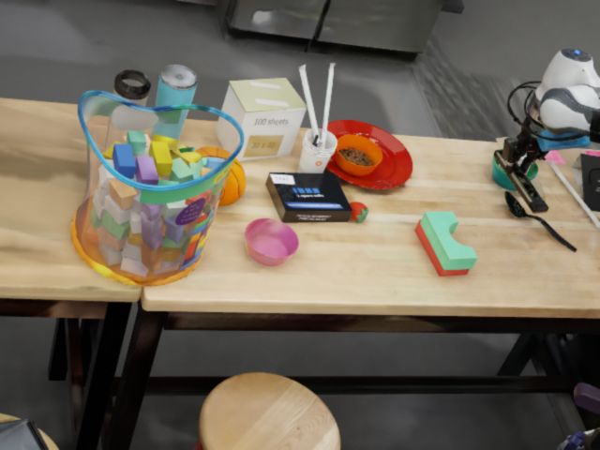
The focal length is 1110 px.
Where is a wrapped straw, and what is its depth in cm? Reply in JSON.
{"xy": [329, 77], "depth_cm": 260.7}
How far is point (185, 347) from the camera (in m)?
3.51
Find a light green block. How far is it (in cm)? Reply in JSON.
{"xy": [460, 256], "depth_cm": 250.0}
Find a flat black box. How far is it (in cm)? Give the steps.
Pixel: (296, 195)
Edges: (271, 197), (345, 197)
Size in pixels = 345 - 271 = 74 px
Physical size ≈ 17.7 cm
Depth = focal length * physical size / size in pixels = 1110 * 17.7 / 74 = 265.5 cm
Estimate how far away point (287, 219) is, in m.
2.53
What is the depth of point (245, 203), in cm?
254.8
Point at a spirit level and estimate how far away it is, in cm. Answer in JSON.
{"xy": [517, 172], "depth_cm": 267.4}
